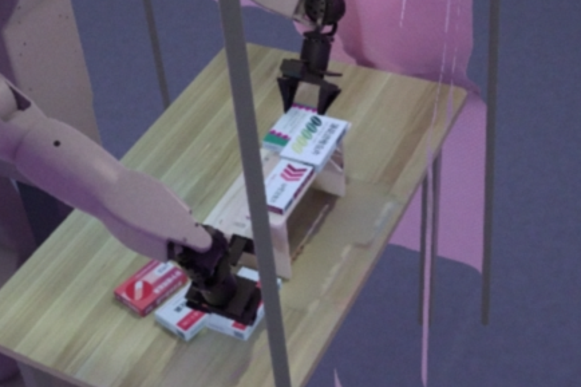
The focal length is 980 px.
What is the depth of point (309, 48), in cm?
188.3
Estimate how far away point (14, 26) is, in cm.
172.5
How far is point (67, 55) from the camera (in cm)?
188.0
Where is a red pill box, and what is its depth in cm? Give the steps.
Position in the image: (163, 280)
Opposite edges: (125, 306), (175, 265)
Span in pixels = √((175 − 125)² + (306 − 265)²) = 65 px
Real span ≈ 11.6 cm
Depth = focal length × real span / span in pixels = 980 × 11.6 / 65 = 174.9 cm
